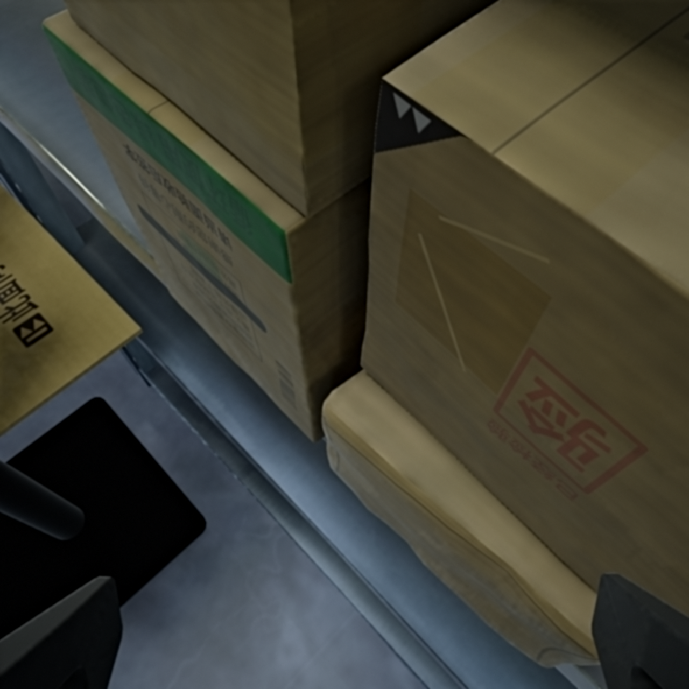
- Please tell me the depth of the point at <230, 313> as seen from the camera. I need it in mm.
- 279 mm
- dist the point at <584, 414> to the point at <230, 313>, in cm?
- 18.3 cm
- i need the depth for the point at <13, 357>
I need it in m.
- 0.483 m
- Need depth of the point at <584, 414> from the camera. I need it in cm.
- 13.7 cm
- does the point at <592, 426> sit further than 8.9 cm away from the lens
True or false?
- true
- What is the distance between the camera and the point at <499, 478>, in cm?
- 20.0 cm
